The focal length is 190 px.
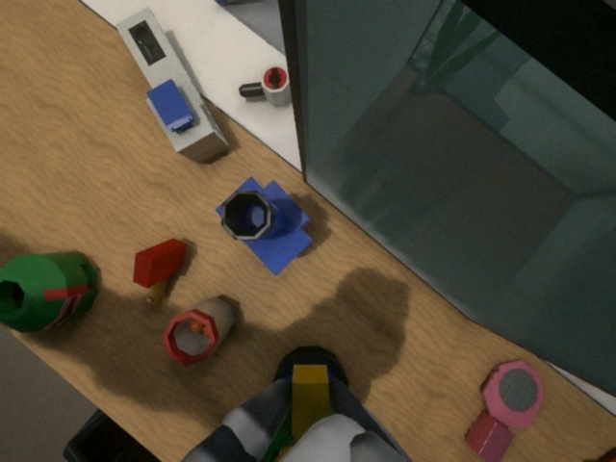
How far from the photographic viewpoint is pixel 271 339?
0.175 metres

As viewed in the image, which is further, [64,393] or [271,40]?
[64,393]

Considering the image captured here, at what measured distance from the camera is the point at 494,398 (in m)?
0.165

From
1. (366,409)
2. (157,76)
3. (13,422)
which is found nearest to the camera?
(366,409)

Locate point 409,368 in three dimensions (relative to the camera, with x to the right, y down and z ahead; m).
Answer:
(0.090, 0.122, 0.173)

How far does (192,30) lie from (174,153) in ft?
0.391

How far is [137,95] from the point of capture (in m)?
0.183

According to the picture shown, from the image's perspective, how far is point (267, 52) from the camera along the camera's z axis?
0.183m

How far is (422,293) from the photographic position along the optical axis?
174 mm

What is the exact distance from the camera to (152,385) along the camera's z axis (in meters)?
0.176

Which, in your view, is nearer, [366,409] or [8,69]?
[366,409]

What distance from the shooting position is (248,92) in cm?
17.0

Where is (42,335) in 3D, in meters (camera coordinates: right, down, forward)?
(-0.243, 0.096, 0.178)

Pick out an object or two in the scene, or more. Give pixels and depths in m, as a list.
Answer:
- cup (221,319): 0.157 m
- tap (148,272): 0.141 m
- pink screen (491,435): 0.157 m
- light grey rectangular box (207,139): 0.150 m
- green dome-shaped cover (33,293): 0.146 m

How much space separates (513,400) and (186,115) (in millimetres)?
345

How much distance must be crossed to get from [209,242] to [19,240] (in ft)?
0.583

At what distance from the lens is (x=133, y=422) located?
0.175 metres

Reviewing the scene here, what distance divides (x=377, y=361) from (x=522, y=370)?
123mm
